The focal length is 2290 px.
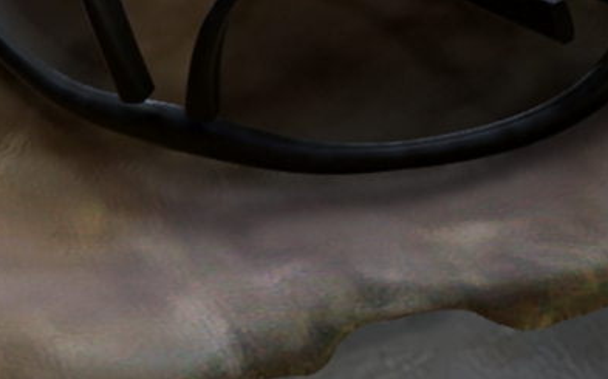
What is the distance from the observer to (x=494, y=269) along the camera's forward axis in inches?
12.36

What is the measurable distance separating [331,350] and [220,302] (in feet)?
0.074

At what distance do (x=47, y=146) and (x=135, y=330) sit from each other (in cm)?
6.2

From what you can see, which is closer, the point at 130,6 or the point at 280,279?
the point at 280,279

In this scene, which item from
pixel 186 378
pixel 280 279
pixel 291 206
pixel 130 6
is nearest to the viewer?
pixel 186 378

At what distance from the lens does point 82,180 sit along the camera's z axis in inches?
14.35

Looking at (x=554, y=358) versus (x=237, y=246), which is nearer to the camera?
(x=237, y=246)

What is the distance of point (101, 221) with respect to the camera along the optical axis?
0.355m

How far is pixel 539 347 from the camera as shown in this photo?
0.367 metres

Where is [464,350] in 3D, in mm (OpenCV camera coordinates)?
(26, 26, 367)

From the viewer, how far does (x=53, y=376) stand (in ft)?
1.006

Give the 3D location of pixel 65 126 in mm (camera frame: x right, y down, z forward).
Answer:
(-39, -10, 374)

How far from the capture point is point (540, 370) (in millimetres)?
365

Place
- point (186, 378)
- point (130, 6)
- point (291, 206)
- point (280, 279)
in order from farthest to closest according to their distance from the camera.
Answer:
point (130, 6) > point (291, 206) > point (280, 279) > point (186, 378)

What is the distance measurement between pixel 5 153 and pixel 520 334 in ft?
0.289

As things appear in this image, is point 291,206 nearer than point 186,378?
No

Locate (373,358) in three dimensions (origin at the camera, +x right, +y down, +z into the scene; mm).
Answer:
(11, 27, 366)

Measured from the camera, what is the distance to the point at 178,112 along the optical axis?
353 mm

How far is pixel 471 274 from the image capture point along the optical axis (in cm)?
31.4

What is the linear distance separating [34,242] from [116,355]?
0.044 m

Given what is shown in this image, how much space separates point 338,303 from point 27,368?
0.043 m

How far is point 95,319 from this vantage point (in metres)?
0.322

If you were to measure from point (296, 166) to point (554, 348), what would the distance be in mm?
53
